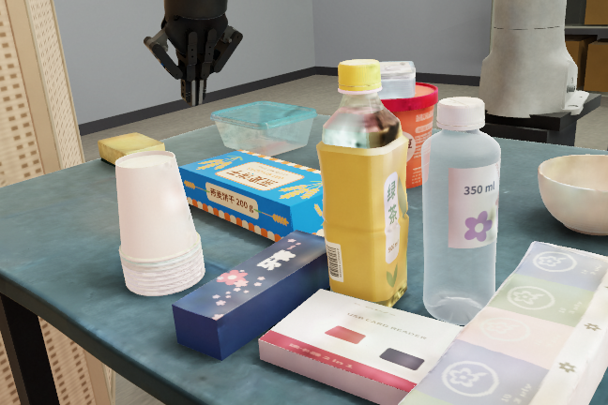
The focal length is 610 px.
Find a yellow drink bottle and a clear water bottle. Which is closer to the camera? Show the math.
Yellow drink bottle: pixel (377, 266), depth ~ 47.7 cm
Clear water bottle: pixel (462, 187), depth ~ 42.5 cm
Compare the depths: 42.5 < 47.7
Answer: clear water bottle
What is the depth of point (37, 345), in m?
0.839
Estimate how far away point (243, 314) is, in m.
0.460
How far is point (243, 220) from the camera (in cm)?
67.9
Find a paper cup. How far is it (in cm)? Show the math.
Position in the image: (156, 235)
Edge pixels: (155, 151), (160, 261)
Span in pixels = sqrt((160 - 155)**2 + (261 - 151)**2) = 110 px
Real span ~ 10.4 cm
Distance from the camera = focal length * real span / span in pixels = 610 * 10.4 / 110 = 57.7 cm
